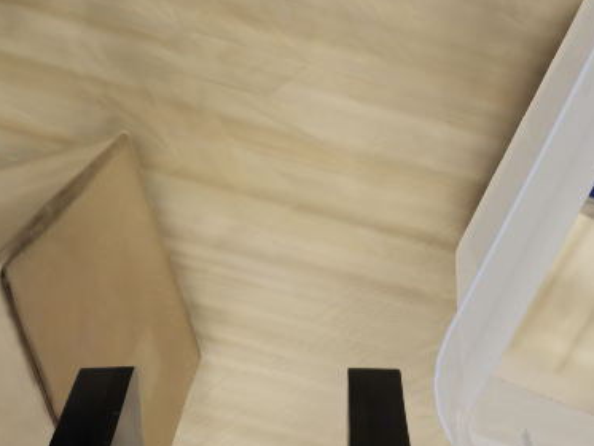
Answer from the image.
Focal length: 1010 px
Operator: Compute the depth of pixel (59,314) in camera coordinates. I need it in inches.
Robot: 11.8 inches
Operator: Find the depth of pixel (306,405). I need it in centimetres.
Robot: 45.4 centimetres
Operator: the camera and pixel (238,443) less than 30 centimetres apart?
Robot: no
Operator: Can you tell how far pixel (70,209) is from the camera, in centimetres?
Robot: 32.5 centimetres
